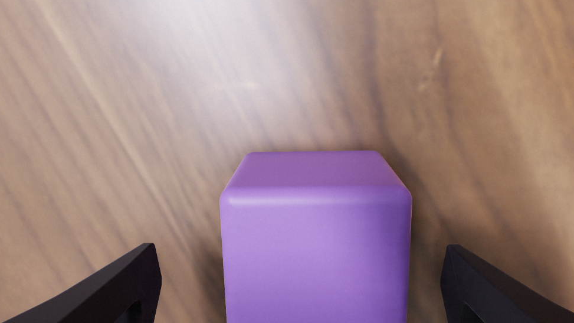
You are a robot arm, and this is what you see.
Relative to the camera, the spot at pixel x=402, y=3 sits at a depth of 0.121m.
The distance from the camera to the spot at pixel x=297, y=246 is 0.094m.
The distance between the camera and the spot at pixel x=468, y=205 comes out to 0.133m.
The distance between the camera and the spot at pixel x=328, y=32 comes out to 0.123m.
